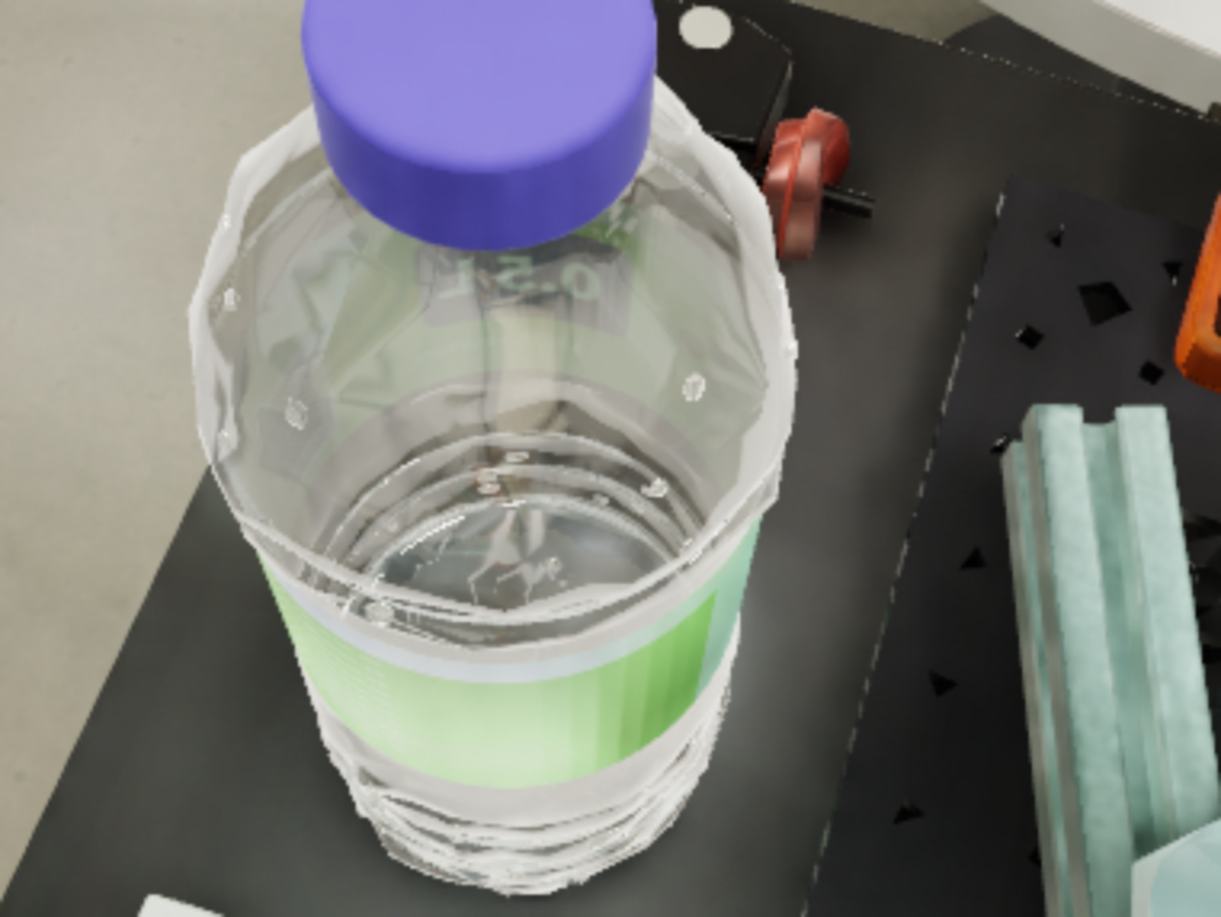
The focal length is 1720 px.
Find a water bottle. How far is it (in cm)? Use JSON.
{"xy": [504, 347], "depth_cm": 15.8}
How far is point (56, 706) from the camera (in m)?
1.13
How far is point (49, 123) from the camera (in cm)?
132.3
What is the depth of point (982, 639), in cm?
32.1
